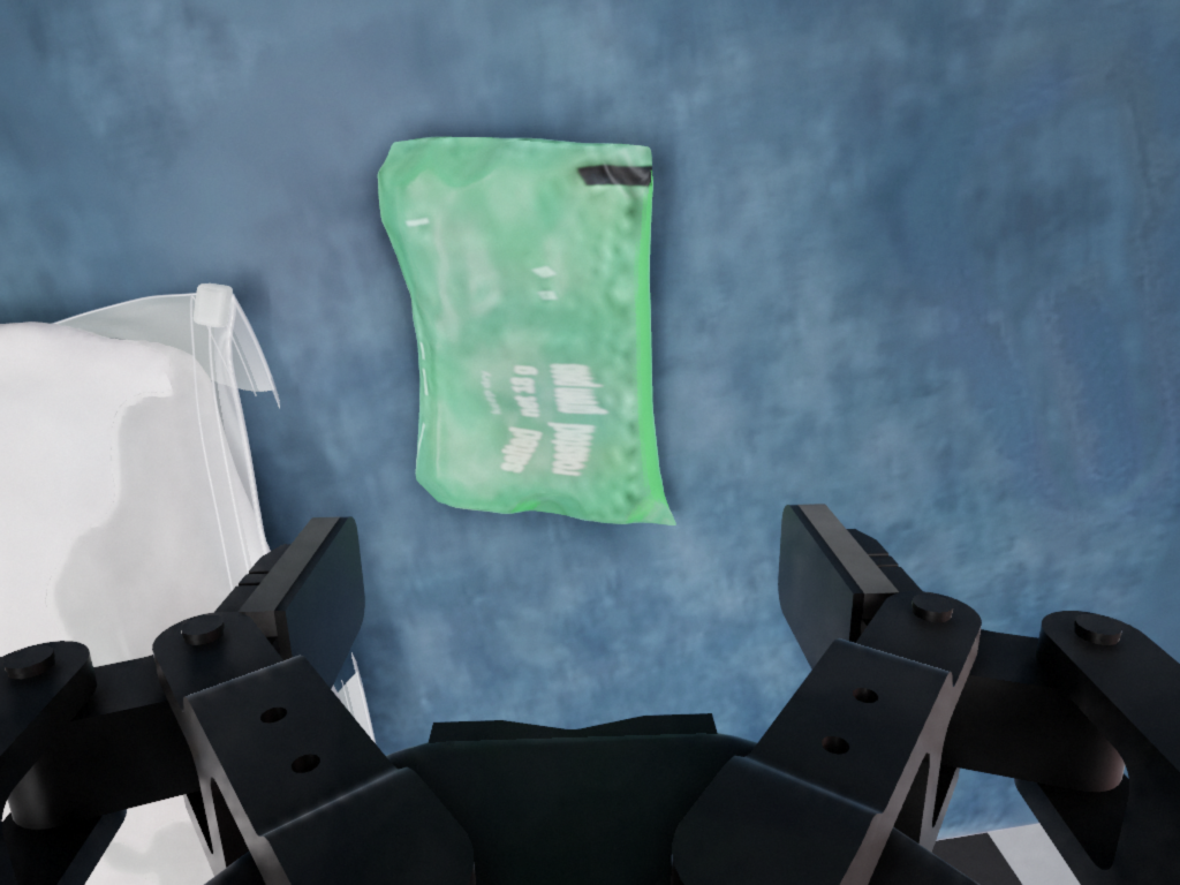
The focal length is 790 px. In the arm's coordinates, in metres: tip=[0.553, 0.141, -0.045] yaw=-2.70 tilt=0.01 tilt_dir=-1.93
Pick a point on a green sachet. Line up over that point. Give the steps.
Green sachet: pixel (475, 247)
Going straight down, the gripper lands at: (569, 459)
Offset right in the image ≈ -0.021 m
Offset up in the image ≈ 0.054 m
Image right, in the arm's axes = (cos(yaw), sin(yaw)) = (cos(-2.70), sin(-2.70)) = (-0.904, -0.427)
Image up, in the arm's axes = (-sin(yaw), cos(yaw)) = (0.427, -0.904)
Move = offset right · image right + offset up · image up = -0.021 · (-0.904, -0.427) + 0.054 · (0.427, -0.904) = (0.042, -0.040) m
New position = tip + move = (0.553, 0.141) + (0.042, -0.040) = (0.595, 0.101) m
Distance to move = √(0.042² + (-0.040)²) = 0.058 m
Already lined up (within 0.02 m)? 0.058 ≥ 0.02, so no
